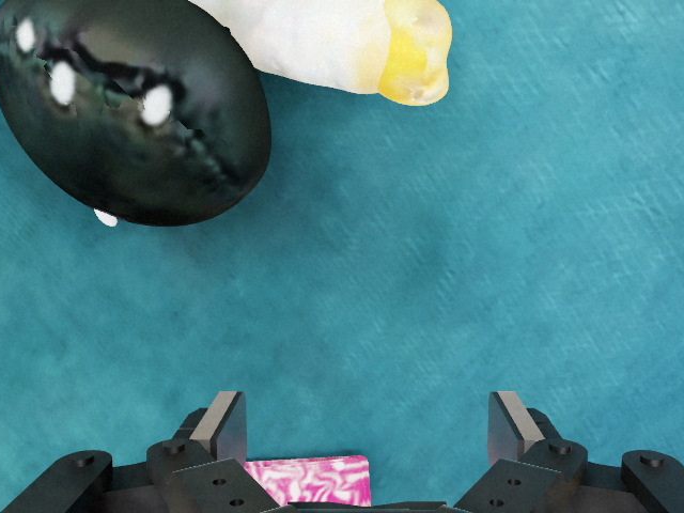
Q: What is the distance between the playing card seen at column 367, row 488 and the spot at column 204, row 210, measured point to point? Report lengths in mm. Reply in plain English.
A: The distance separating the playing card seen at column 367, row 488 and the spot at column 204, row 210 is roughly 134 millimeters.
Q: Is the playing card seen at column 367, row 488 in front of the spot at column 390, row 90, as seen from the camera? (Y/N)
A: N
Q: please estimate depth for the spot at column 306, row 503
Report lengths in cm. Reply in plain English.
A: The depth of the spot at column 306, row 503 is 13 centimeters.
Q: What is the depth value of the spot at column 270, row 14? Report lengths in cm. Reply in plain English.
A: In this image, the depth of the spot at column 270, row 14 is roughly 20 centimeters.
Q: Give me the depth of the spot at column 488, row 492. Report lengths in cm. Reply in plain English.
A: From where the picture was taken, the spot at column 488, row 492 is about 12 centimeters away.
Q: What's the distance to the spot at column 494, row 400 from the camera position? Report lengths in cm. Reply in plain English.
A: In this image, the depth of the spot at column 494, row 400 is roughly 19 centimeters.
